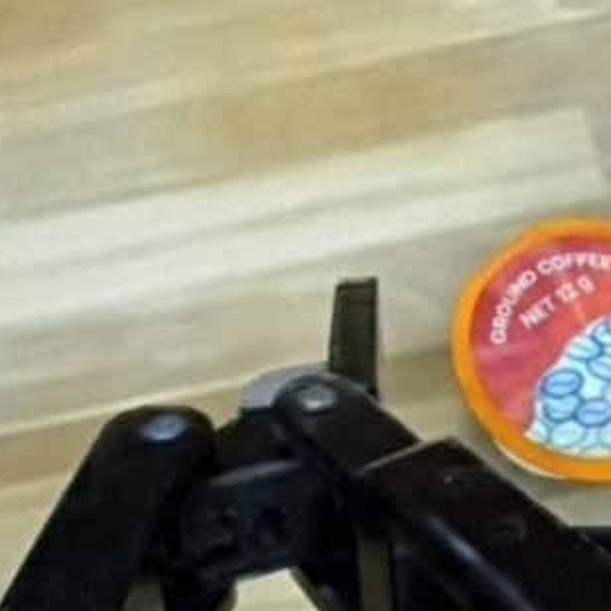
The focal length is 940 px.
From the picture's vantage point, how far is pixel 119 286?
23.6cm

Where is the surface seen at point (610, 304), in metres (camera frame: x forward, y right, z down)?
(0.174, 0.057, 0.000)

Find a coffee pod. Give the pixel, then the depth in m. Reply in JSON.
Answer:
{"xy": [592, 343], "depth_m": 0.172}

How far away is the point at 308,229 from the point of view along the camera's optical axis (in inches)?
9.28

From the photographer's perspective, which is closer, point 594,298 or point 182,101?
point 594,298

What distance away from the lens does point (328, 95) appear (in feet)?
0.82

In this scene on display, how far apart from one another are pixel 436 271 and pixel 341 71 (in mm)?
63

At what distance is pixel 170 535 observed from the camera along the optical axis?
0.386 ft

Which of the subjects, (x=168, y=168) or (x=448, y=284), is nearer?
(x=448, y=284)

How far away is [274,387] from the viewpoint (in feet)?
0.44

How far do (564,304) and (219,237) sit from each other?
9.5 cm

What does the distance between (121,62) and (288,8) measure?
0.05 metres

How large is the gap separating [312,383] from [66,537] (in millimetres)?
37

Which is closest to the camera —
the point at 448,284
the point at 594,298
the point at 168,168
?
the point at 594,298

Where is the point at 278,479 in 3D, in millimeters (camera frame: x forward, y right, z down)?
(116, -3, 21)

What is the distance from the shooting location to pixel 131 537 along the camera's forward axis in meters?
0.10

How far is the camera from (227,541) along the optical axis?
120 millimetres

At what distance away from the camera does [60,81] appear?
0.26 m
